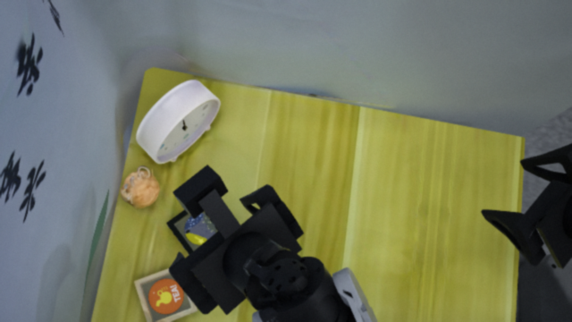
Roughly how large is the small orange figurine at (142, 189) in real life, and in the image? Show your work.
Actual size ≈ 5.1 cm
Opposite edges: (128, 174), (154, 201)
Size in pixels = √((154 - 128)² + (201 - 174)²) = 37 px
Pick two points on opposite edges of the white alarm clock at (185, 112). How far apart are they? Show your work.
Actual size ≈ 11.5 cm
Opposite edges: (146, 152), (208, 90)
Size in pixels = √((208 - 146)² + (152 - 90)²) = 88 px
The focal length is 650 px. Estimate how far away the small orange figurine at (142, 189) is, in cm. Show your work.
Distance = focal length × actual size / size in pixels = 650 × 5.1 / 37 = 89.6 cm
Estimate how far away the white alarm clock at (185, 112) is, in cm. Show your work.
Distance = focal length × actual size / size in pixels = 650 × 11.5 / 88 = 84.9 cm
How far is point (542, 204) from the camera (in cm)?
65.8
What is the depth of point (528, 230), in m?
0.651
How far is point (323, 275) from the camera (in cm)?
51.8
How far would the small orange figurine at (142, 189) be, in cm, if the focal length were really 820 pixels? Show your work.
Distance = focal length × actual size / size in pixels = 820 × 5.1 / 37 = 113.0 cm
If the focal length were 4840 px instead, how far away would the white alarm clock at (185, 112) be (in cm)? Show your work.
Distance = focal length × actual size / size in pixels = 4840 × 11.5 / 88 = 632.5 cm
